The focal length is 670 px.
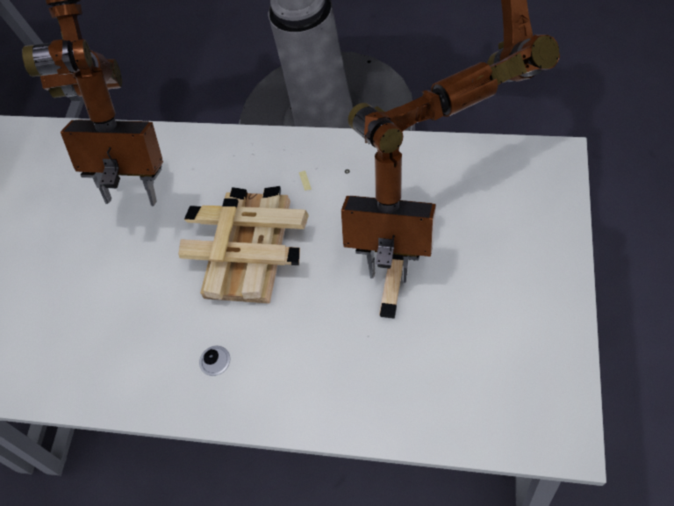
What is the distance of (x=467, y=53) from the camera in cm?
254.0

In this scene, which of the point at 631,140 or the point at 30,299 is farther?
the point at 631,140

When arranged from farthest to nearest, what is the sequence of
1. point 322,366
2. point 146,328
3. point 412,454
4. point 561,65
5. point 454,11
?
point 454,11 > point 561,65 > point 146,328 > point 322,366 > point 412,454

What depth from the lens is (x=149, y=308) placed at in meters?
1.31

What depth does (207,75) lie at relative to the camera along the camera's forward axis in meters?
2.67

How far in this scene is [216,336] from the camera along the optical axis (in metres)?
1.26

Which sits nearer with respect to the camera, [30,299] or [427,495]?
[30,299]

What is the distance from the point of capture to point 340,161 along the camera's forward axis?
4.680 feet

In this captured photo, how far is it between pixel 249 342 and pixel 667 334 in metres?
1.29

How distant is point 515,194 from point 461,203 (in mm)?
108

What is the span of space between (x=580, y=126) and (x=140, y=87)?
1.68 m

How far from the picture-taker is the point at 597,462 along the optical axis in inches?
42.04

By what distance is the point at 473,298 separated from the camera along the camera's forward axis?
1.23m

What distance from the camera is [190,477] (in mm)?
1899

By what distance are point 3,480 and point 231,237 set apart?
1230 millimetres

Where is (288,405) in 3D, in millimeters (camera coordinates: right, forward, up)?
(-86, 1181, -268)

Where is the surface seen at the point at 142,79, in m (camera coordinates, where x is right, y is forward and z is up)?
(-0.783, 2.703, 0.698)

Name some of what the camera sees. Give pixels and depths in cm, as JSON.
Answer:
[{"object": "wooden leg", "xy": [254, 253], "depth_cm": 126.0}]
